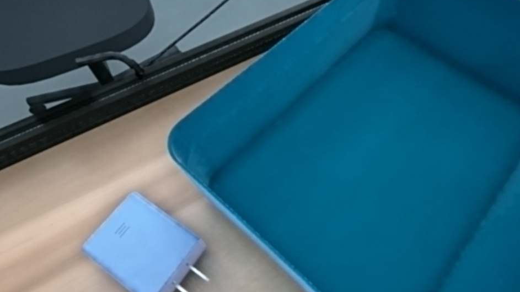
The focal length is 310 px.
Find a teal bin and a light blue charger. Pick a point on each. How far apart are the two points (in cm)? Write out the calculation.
Teal bin: at (481, 96), depth ≈ 26.7 cm
Light blue charger: at (137, 245), depth ≈ 18.2 cm
Difference in the image plane ≈ 28.0 cm
Depth difference = 26.7 − 18.2 = 8.5 cm
Straight-line distance = √(difference in the image plane² + depth difference²) = √(28.0² + 8.5²) = 29.3 cm
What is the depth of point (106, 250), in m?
0.18
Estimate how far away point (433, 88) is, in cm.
27.1
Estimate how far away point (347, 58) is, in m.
0.28
